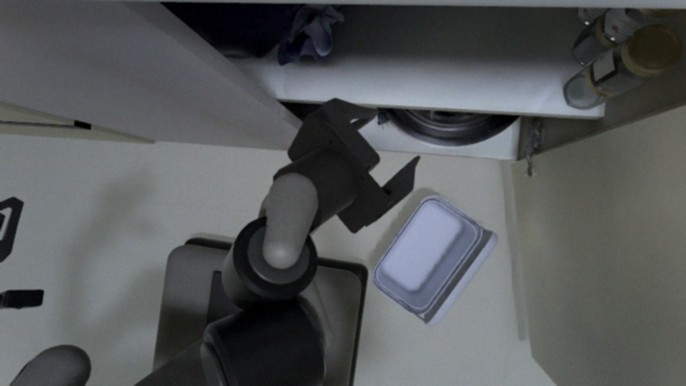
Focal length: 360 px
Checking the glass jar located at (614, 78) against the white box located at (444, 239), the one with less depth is the glass jar.
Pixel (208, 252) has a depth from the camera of 34.0 inches.
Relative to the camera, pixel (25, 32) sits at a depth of 11.0 inches.
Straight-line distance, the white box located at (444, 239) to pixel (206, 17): 29.0 inches.
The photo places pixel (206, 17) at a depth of 17.9 inches.
